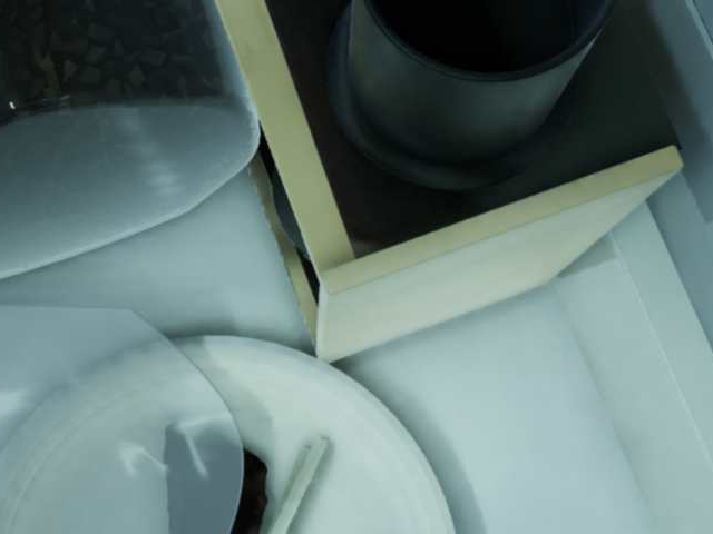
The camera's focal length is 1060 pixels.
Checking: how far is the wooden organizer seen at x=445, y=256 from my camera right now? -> 0.332 m
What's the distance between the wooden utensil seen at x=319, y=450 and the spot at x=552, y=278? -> 0.143 m
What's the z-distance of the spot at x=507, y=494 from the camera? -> 0.513 m
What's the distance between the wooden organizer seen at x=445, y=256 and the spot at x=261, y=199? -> 0.210 m
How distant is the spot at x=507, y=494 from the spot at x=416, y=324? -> 0.097 m
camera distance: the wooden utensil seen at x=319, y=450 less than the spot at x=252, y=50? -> no
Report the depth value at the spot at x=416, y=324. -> 0.491 m
